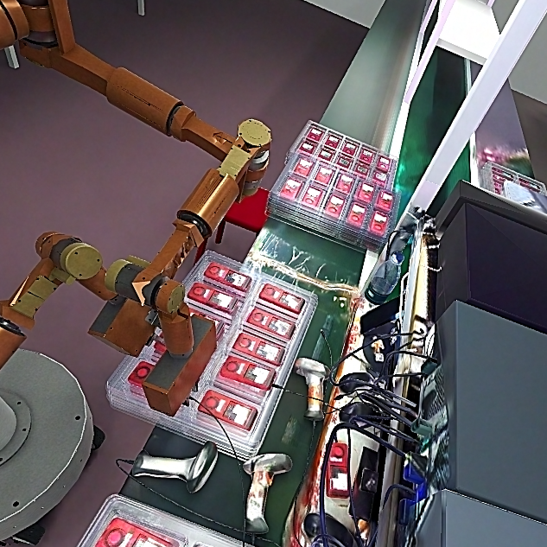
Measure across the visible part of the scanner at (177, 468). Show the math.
Actual size ≈ 14.7 cm
Edge pixels: (134, 475), (214, 464)
Size in pixels = √((214 − 134)² + (475 − 464)²) = 81 px
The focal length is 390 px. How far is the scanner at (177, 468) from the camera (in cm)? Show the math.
Depth = focal length × actual size / size in pixels = 390 × 14.7 / 81 = 70.8 cm
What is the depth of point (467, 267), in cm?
66.8
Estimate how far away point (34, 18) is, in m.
0.621
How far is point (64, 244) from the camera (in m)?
0.533
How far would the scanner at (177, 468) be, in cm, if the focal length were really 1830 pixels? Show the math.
Depth = focal length × actual size / size in pixels = 1830 × 14.7 / 81 = 332.1 cm
